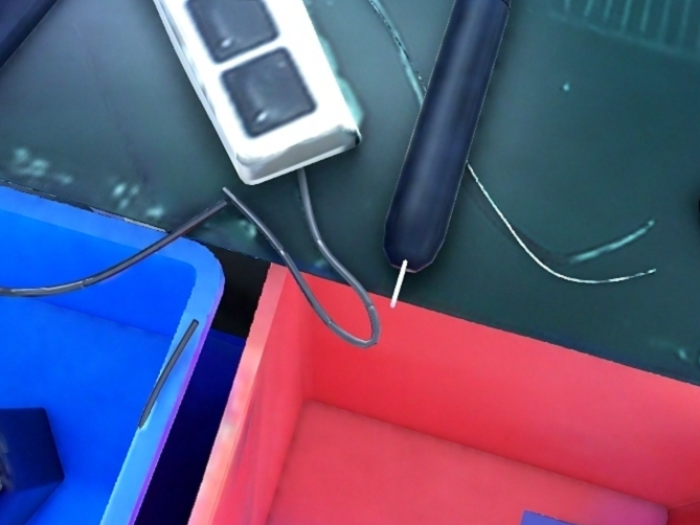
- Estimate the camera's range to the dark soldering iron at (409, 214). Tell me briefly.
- Estimated at 22.0in.
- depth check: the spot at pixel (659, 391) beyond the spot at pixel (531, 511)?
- No
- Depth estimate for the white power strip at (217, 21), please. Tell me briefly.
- It's about 22.1in away.
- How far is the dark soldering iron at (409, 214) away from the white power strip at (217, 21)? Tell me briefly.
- I get 6.1in.
